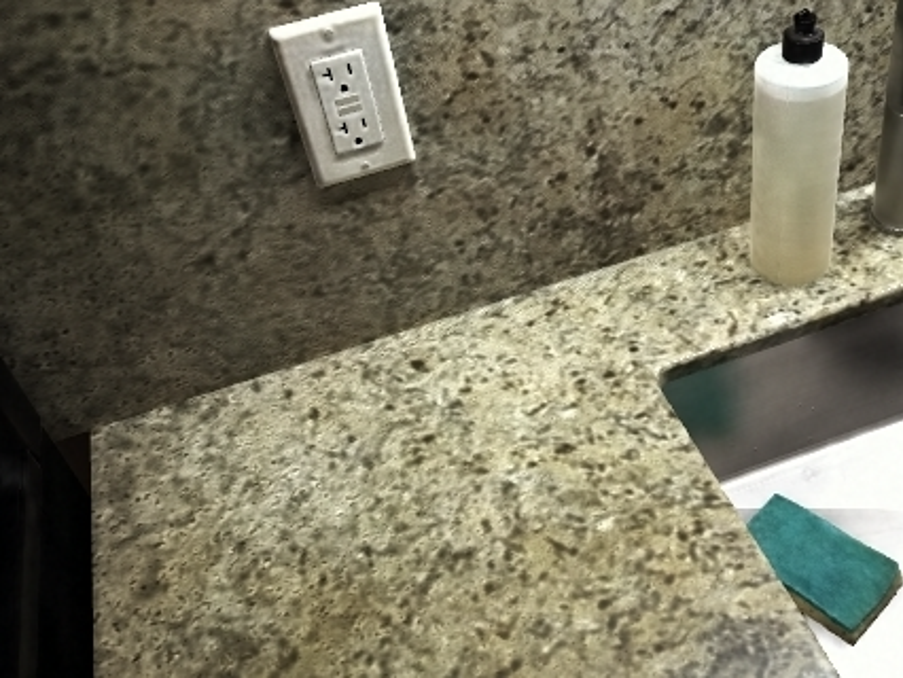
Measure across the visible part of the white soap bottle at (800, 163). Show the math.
Real size ≈ 6.0 cm
Edges: (752, 161), (839, 166)
Size in pixels = sqrt((839 - 752)^2 + (166 - 161)^2) = 87 px
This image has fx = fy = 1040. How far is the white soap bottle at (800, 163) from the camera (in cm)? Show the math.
Depth = focal length * real size / size in pixels = 1040 * 6.0 / 87 = 71.7 cm
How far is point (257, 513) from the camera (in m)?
0.693
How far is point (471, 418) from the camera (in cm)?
73.4
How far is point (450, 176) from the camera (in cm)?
73.5
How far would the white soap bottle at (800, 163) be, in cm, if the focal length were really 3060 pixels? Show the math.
Depth = focal length * real size / size in pixels = 3060 * 6.0 / 87 = 211.0 cm
